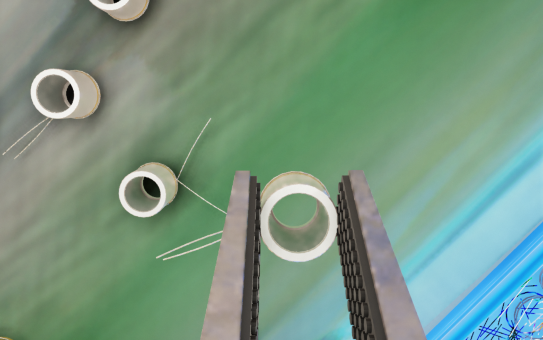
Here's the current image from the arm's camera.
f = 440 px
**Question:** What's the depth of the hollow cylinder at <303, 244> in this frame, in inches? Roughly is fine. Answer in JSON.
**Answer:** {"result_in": 6}

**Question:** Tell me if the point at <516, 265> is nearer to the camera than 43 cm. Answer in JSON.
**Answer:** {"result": true}

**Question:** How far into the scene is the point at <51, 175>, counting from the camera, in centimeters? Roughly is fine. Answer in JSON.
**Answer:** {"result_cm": 26}

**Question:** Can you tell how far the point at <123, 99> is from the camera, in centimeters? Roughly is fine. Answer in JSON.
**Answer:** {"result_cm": 25}

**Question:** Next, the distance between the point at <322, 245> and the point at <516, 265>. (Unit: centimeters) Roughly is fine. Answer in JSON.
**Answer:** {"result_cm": 13}

